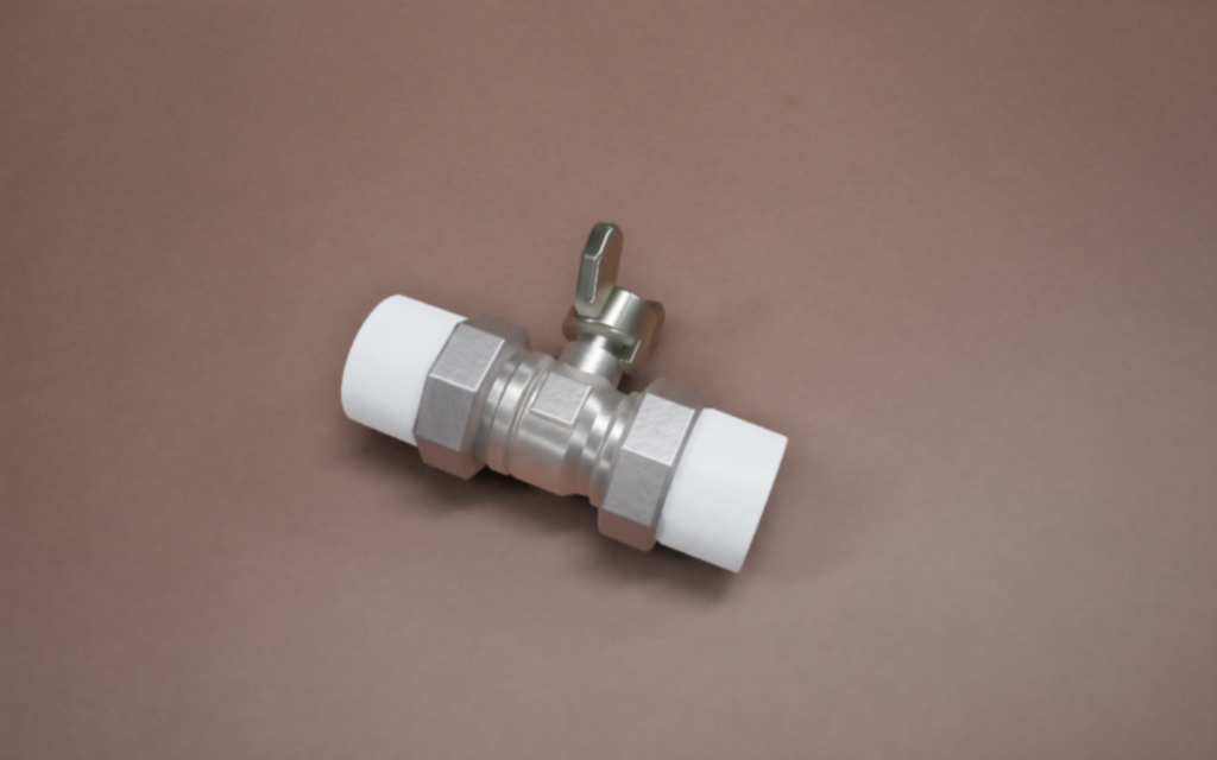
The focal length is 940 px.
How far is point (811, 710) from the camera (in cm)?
19.5
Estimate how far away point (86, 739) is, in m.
0.190
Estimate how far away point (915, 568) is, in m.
0.211
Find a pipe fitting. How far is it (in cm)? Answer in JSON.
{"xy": [691, 469], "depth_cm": 18.7}
